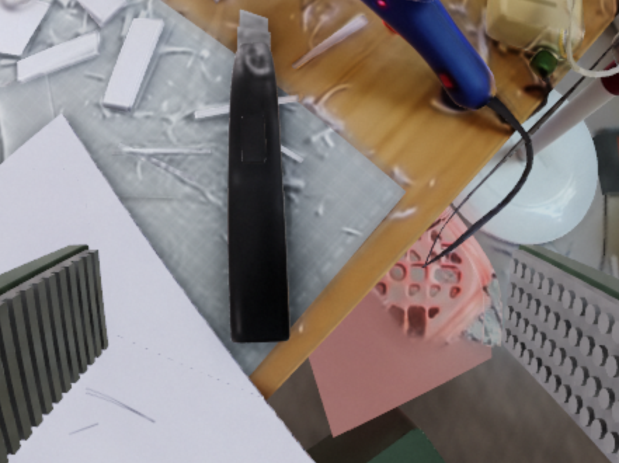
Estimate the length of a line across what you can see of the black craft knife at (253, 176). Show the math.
Real size ≈ 2.7 cm
Edges: (227, 177), (281, 175)
Apparent size = sqrt((281 - 227)^2 + (177 - 175)^2) = 54 px
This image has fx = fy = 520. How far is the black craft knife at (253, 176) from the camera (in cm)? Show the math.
Depth = focal length * real size / apparent size = 520 * 2.7 / 54 = 26.0 cm
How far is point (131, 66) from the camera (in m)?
0.262
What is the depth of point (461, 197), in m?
0.933
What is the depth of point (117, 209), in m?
0.260
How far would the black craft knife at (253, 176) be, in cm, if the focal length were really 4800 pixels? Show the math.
Depth = focal length * real size / apparent size = 4800 * 2.7 / 54 = 240.0 cm
